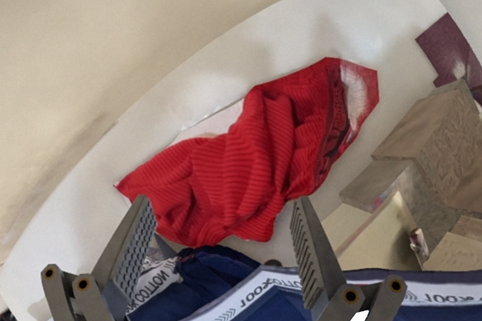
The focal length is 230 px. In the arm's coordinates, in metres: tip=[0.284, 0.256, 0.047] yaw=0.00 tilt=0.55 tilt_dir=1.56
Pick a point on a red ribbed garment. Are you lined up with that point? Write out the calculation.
Red ribbed garment: pixel (241, 166)
Spot straight below the gripper: (230, 184)
Offset right in the picture ≈ 0.011 m
Offset up in the picture ≈ 0.019 m
Picture right, in the arm's axes = (cos(yaw), sin(yaw)) = (cos(0.00), sin(0.00)) = (1.000, 0.000)
Picture up, in the arm's axes = (-sin(yaw), cos(yaw)) = (0.000, 1.000)
Move = offset right × picture right + offset up × picture up = 0.011 × (1.000, 0.000) + 0.019 × (0.000, 1.000) = (0.011, 0.019) m
Target = tip + move = (0.284, 0.256) + (0.011, 0.019) = (0.295, 0.275) m
Distance to move = √(0.011² + 0.019²) = 0.022 m
Lined up (within 0.02 m)? 0.022 ≥ 0.02, so no
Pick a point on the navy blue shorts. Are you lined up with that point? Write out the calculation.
Navy blue shorts: pixel (207, 281)
Spot straight below the gripper: (230, 184)
Offset right in the picture ≈ -0.026 m
Offset up in the picture ≈ -0.107 m
Picture right, in the arm's axes = (cos(yaw), sin(yaw)) = (cos(0.00), sin(0.00)) = (1.000, 0.000)
Picture up, in the arm's axes = (-sin(yaw), cos(yaw)) = (0.000, 1.000)
Move = offset right × picture right + offset up × picture up = -0.026 × (1.000, 0.000) + (-0.107) × (0.000, 1.000) = (-0.026, -0.107) m
Target = tip + move = (0.284, 0.256) + (-0.026, -0.107) = (0.258, 0.149) m
Distance to move = √((-0.026)² + (-0.107)²) = 0.110 m
Lined up (within 0.02 m)? 0.110 ≥ 0.02, so no
